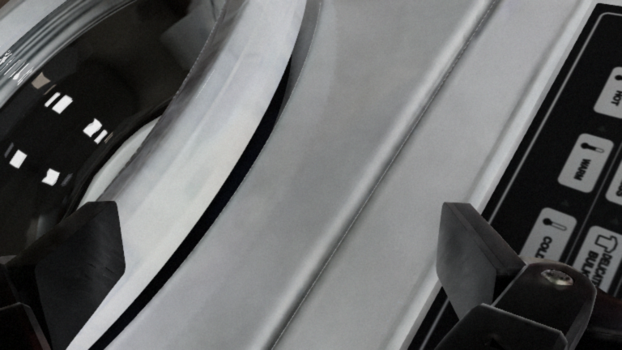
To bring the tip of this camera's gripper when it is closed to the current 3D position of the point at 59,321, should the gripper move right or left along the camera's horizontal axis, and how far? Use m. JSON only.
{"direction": "left", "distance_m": 0.043}

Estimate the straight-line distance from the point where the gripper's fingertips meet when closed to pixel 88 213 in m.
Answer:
0.053

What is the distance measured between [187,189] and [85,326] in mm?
77

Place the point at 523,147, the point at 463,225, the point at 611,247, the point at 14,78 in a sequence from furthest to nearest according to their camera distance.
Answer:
the point at 14,78 > the point at 523,147 > the point at 611,247 > the point at 463,225

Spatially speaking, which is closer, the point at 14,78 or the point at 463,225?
the point at 463,225

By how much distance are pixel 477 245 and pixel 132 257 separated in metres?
0.164

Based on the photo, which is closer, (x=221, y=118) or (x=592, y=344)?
(x=592, y=344)

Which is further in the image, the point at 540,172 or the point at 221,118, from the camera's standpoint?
the point at 221,118

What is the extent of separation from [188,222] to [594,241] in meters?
0.170

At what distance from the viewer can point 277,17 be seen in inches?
10.01

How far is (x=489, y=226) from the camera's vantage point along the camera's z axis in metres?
0.104

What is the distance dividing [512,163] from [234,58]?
13.9 centimetres

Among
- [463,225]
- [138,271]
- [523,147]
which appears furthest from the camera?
[138,271]

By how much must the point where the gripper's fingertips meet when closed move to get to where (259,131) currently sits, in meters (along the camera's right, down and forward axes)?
(-0.024, -0.040, 0.146)

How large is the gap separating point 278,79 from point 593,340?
0.678 ft

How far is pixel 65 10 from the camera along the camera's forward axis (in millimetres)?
509

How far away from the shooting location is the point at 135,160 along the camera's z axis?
211 millimetres

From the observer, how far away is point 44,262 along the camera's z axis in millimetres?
87

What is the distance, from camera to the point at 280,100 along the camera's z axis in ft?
0.961

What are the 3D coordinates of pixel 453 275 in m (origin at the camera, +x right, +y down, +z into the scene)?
(0.035, 0.024, 0.109)

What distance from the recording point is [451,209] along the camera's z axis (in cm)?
11.3

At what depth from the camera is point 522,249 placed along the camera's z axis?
0.511 feet

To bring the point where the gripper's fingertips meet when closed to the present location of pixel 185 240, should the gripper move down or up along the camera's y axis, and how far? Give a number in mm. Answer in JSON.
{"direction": "down", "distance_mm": 24}

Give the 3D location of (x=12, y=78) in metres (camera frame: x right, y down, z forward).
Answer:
(-0.340, -0.109, 0.513)

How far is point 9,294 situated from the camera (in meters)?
0.071

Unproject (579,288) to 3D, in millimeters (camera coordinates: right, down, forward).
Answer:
(43, 18, 73)

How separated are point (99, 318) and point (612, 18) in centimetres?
26.2
